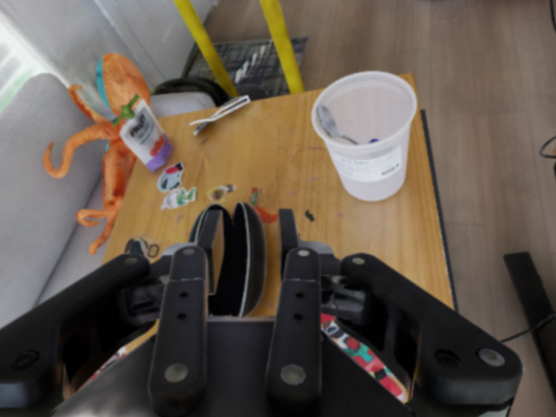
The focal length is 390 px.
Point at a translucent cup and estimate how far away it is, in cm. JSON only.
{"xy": [365, 93], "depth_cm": 48.8}
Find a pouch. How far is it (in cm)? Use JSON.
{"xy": [137, 133], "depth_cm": 63.8}
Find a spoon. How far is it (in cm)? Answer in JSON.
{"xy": [330, 130], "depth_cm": 48.2}
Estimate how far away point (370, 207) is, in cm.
52.2
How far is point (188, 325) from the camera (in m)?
0.095
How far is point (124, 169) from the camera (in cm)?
128.8
